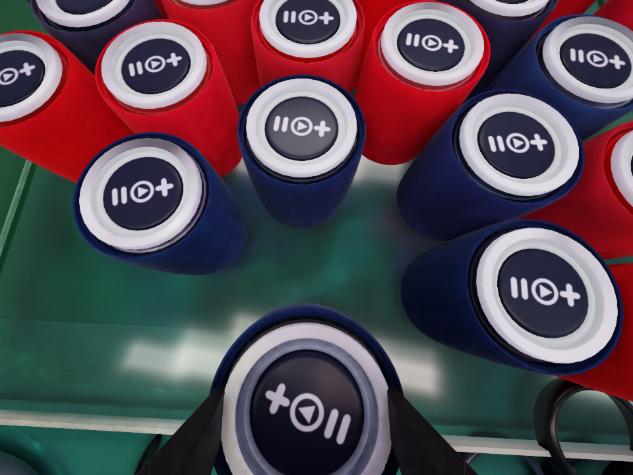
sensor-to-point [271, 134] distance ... 158 millimeters
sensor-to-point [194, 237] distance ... 144 millimeters
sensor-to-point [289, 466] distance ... 98 millimeters
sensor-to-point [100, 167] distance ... 143 millimeters
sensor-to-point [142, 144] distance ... 148 millimeters
